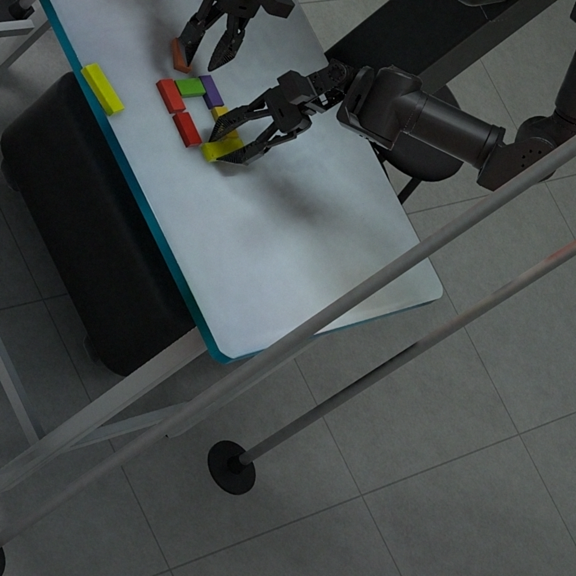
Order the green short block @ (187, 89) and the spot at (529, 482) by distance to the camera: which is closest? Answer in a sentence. Checking the green short block @ (187, 89) against the spot at (529, 482), the one with less depth is the green short block @ (187, 89).
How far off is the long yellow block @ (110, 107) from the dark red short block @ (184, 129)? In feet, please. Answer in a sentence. The distance separating the dark red short block @ (184, 129) and the long yellow block @ (110, 107) is roughly 0.5 ft.
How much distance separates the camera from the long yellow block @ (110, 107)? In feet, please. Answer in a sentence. The long yellow block @ (110, 107) has a depth from the camera of 11.3 ft.
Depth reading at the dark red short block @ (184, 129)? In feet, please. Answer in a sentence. Measured from the camera, the dark red short block @ (184, 129) is 11.6 ft away.
